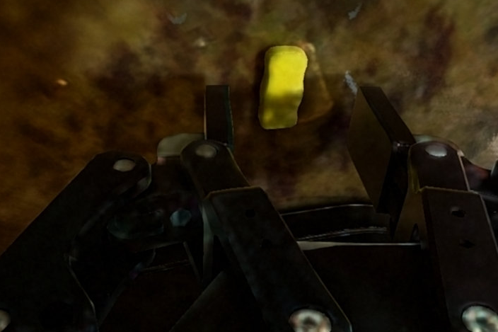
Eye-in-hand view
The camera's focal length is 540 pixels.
In order to align with point column 109, row 37, should the arm translate left or right?
(A) left
(B) right
Answer: (A) left
